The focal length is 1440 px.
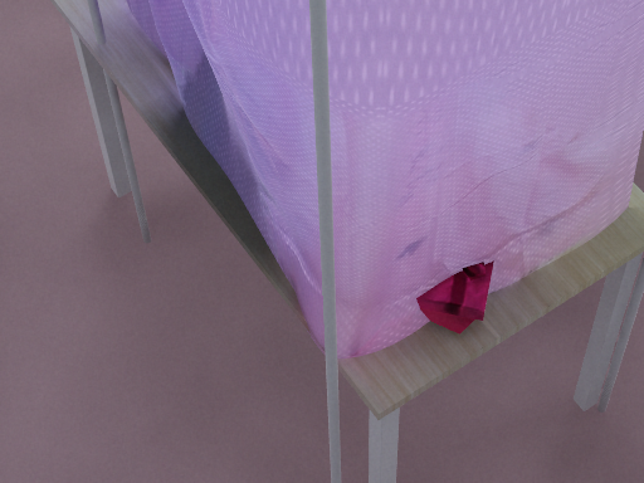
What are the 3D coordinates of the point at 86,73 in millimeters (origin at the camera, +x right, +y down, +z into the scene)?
(-526, -374, 3205)

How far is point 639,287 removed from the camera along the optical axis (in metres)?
2.791

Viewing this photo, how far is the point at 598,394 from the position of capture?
3.217 metres

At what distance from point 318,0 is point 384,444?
1.203 metres

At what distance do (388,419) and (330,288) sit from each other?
1.552ft

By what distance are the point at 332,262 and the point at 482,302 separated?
1.398ft

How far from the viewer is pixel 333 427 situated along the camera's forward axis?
2.586 m

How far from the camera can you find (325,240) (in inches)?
81.50

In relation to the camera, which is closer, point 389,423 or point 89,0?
point 389,423

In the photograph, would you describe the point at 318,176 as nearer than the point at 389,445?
Yes

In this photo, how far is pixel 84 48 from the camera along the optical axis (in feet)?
10.264

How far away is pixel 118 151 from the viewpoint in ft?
11.364

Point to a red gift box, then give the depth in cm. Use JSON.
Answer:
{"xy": [463, 297], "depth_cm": 246.1}

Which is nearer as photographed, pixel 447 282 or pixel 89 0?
pixel 447 282

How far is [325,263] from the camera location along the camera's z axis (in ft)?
6.963

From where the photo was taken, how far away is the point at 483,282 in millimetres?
2475

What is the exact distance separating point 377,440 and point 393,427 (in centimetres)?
5.3

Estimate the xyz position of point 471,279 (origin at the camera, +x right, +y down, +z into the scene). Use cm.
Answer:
(25.6, 6.6, 247.1)
